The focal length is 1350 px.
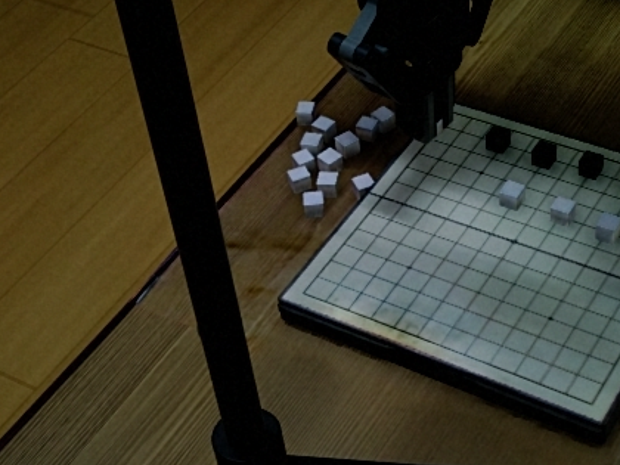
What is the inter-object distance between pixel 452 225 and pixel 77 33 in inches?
64.21

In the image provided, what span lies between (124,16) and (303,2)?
191.6 cm

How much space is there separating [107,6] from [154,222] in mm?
563

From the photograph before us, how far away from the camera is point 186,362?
72.2 cm

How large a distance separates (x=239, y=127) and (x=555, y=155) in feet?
4.279

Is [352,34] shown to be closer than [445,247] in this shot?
Yes

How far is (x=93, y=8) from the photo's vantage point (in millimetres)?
2329

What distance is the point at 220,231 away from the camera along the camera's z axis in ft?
1.484

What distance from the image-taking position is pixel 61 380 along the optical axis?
28.46 inches

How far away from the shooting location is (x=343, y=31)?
2203mm

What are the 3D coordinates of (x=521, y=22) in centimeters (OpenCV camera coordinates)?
(14.2, -14.1, 90.8)

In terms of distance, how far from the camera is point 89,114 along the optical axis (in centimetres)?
211.8

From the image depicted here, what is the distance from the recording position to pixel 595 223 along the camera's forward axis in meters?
0.741

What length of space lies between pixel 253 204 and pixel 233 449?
0.978 ft

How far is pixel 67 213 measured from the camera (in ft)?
6.420

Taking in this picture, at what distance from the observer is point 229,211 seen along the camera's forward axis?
804 mm

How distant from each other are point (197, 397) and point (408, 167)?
19.1 cm

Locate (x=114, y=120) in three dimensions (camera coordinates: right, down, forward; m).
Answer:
(-0.301, -0.173, 2.100)

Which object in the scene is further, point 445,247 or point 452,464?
point 445,247

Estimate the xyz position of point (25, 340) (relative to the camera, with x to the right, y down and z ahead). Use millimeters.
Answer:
(-373, 142, 1785)

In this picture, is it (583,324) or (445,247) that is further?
(445,247)
